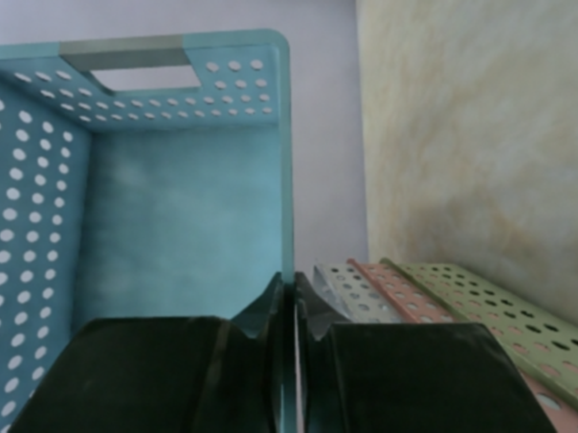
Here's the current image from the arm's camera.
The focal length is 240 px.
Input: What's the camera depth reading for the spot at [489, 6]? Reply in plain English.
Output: Approximately 9.2 in.
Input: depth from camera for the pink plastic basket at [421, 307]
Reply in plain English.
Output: About 6.9 in.
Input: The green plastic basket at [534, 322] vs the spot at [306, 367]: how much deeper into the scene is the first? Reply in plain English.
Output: 4.1 in farther.
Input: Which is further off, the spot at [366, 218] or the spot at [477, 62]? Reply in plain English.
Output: Looks like the spot at [366, 218].
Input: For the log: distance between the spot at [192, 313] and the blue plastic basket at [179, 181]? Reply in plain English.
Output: Around 4.6 in, point to point.
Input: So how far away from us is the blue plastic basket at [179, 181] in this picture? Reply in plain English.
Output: 8.5 in.
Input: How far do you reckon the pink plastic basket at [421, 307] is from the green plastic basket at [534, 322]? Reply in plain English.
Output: Roughly 3.0 in.
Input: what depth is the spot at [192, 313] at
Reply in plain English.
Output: I'd estimate 7.8 in.
